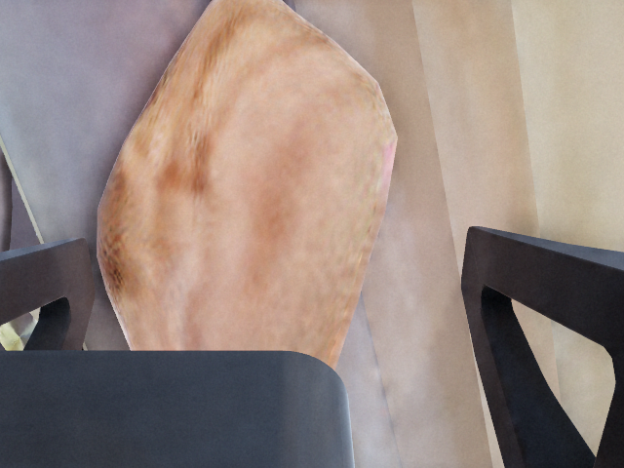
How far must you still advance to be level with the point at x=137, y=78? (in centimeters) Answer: 3.0
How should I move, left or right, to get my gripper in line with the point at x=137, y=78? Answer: left
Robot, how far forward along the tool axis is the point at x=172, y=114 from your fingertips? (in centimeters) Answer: 0.8
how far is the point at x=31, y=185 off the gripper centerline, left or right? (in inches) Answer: left by 2.3
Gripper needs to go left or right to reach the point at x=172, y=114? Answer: left
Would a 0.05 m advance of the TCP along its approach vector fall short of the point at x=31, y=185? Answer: Nope
